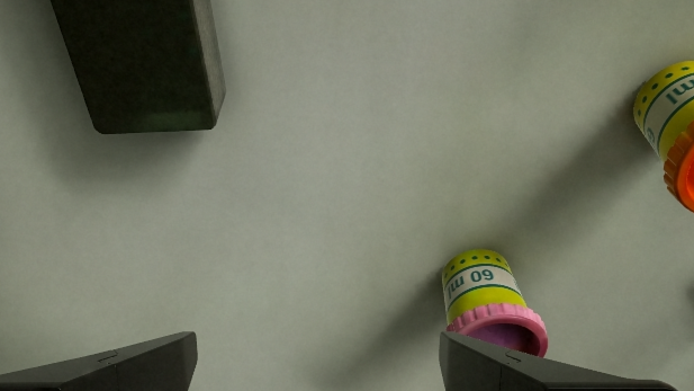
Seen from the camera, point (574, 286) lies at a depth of 33 cm.
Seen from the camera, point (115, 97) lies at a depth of 22 cm.
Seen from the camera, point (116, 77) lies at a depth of 22 cm.
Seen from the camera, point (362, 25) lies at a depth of 24 cm.
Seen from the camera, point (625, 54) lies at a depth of 25 cm.
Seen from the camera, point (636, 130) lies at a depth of 27 cm.
